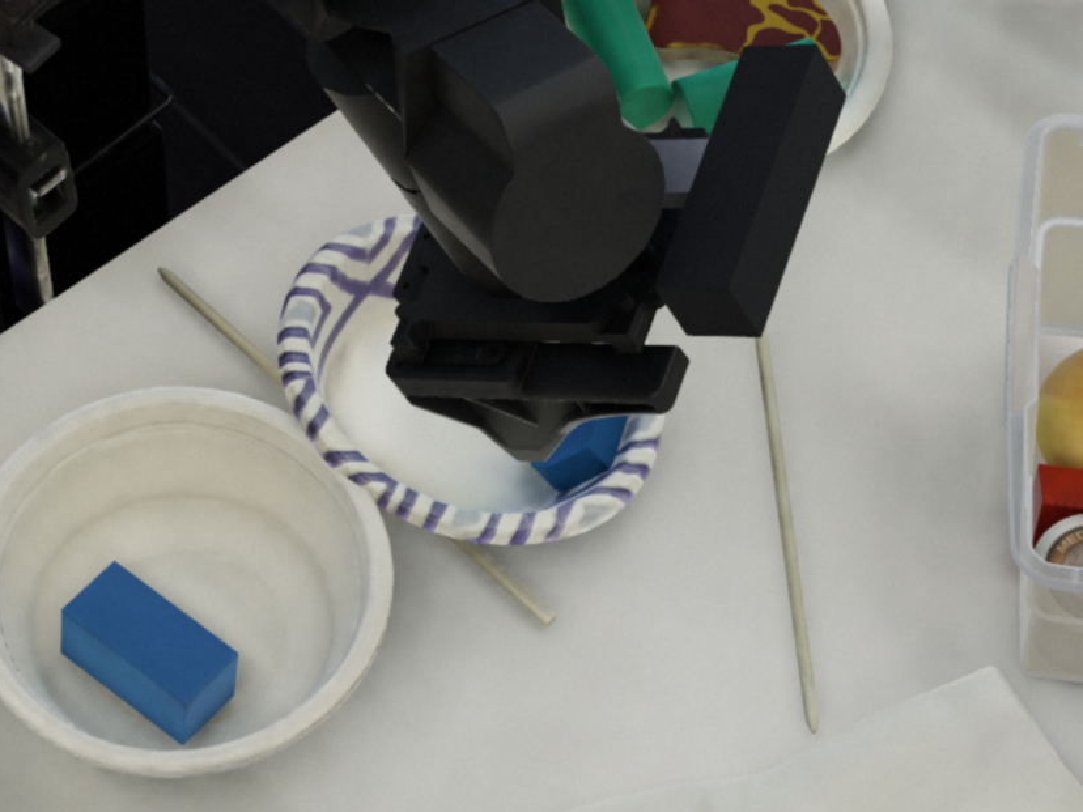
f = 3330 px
what depth is the blue block at <147, 667> at
3.9 feet.
I'm curious how long the blue block at <147, 667> is.
0.2 feet.
Compute the depth of the stick at <789, 552> in camera coordinates.
4.1 feet.
Measured side to side, is the blue block at <147, 667> larger than 0.06 feet? (Y/N)
Y.
